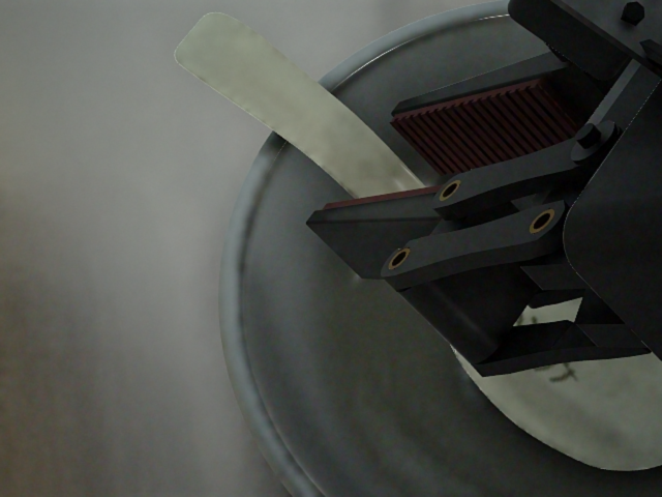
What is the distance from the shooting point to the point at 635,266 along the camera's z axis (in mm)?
253

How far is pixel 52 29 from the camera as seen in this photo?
0.498 m

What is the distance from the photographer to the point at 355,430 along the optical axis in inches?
16.67

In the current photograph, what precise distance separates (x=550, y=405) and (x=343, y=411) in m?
0.057

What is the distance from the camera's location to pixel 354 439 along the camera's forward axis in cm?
42.1

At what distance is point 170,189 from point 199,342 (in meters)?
0.051

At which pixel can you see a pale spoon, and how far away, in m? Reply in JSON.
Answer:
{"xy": [298, 117], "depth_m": 0.400}

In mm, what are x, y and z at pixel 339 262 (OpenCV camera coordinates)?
(3, 4, 439)

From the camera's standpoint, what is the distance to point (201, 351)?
44.9cm

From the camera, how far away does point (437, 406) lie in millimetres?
436

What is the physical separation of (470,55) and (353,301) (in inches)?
3.06

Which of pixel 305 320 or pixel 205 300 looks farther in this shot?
pixel 205 300

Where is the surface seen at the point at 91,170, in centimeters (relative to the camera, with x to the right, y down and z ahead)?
(-7.5, -2.4, 47.6)

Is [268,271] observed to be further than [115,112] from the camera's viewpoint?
No

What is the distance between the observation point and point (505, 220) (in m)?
0.296

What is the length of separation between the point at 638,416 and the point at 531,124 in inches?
4.01

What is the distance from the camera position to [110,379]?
447mm
